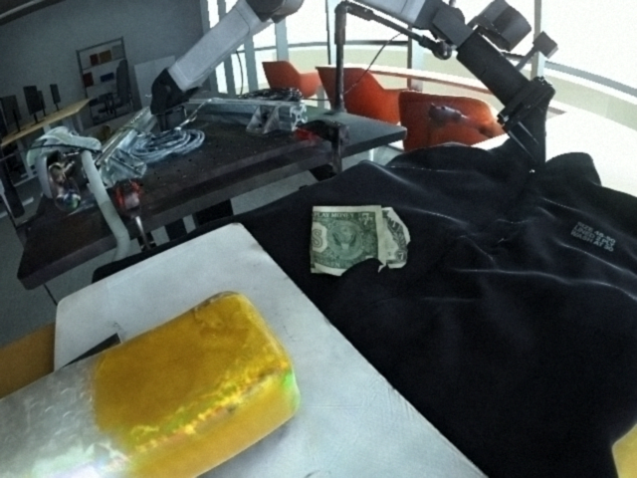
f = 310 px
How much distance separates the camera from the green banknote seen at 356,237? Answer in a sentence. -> I'd say 10.6 inches.
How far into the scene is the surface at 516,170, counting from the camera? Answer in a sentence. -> It's roughly 14.7 inches from the lens.
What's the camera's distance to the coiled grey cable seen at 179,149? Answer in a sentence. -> I'd estimate 16.3 inches.
